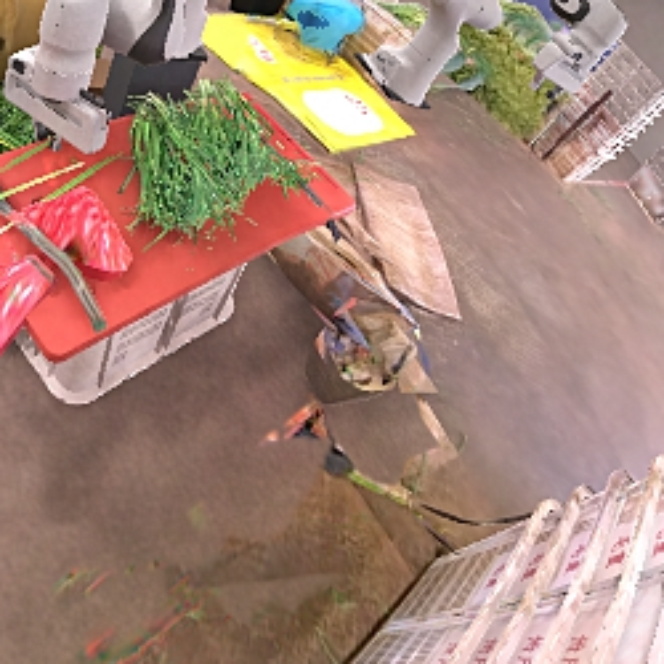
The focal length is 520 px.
**Depth to the point at (126,606), please. I need it in mm.**
768 millimeters.

**Depth to the point at (272,166), please. I need it in mm.**
819 millimeters.

**Depth to the point at (6,564), please. I need it in mm.**
686 millimeters.

**Depth to the point at (431,436), please. I need it in mm.**
1395 millimeters.

**Depth to the point at (158,596), please. I need it in mm.**
809 millimeters.

**Depth to the point at (166,320), please. I need it in mm.**
968 millimeters.

**Please report the distance between the lens and the point at (94,269). I need it in mm.**
624 millimeters.

**distance the point at (431,436) and the point at (126,606)
I need it in mm.**
902 millimeters.

